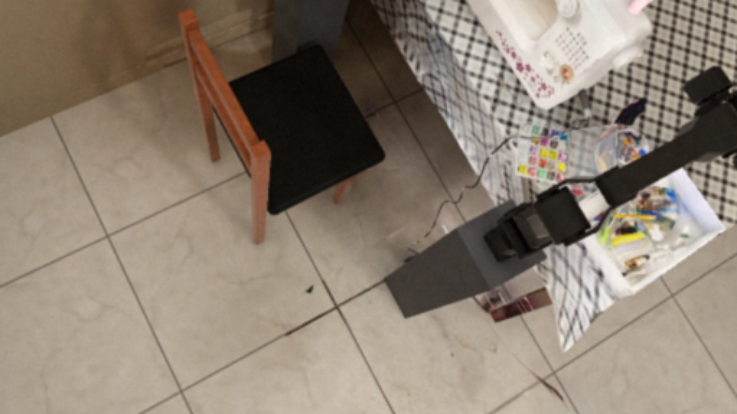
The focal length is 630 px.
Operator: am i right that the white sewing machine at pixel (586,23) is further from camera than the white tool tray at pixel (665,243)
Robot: no
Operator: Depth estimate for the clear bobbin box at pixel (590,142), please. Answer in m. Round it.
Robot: 1.3
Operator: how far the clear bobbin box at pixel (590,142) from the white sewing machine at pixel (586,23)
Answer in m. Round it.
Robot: 0.3
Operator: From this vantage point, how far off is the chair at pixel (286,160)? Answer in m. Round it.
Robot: 1.6
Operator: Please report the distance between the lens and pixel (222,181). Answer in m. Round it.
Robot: 2.0
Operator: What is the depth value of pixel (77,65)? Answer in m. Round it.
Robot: 1.8
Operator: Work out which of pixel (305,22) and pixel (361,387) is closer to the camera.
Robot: pixel (305,22)
